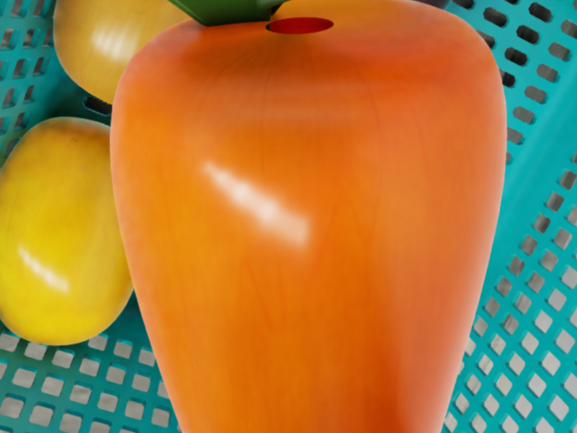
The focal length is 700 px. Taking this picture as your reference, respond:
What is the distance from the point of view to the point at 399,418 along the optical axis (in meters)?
0.063

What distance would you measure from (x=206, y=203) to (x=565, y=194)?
255 millimetres

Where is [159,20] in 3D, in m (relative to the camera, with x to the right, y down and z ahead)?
(-0.038, -0.059, 0.211)

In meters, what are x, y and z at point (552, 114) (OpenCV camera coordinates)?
(0.111, -0.043, 0.288)

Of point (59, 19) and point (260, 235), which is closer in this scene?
point (260, 235)

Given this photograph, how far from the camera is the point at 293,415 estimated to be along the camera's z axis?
0.061 meters

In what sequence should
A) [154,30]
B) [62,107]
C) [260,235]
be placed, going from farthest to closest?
1. [62,107]
2. [154,30]
3. [260,235]

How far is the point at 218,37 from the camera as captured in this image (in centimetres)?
5.7

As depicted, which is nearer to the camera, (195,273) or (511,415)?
(195,273)

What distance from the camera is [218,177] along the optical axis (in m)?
0.049

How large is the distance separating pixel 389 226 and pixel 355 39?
0.015 meters

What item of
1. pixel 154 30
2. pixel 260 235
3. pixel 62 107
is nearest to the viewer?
pixel 260 235

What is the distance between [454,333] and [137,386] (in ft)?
0.928

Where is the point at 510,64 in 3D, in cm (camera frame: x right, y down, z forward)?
(9.0, -6.2, 27.9)

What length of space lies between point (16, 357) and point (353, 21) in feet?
0.787

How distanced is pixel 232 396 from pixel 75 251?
0.618ft

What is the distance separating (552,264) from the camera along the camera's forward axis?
1.215 feet

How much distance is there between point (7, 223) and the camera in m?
0.237

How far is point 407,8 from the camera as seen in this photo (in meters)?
0.061

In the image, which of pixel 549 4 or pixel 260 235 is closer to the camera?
pixel 260 235

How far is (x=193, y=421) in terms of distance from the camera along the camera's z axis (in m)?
0.067

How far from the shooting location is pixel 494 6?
27.1 centimetres
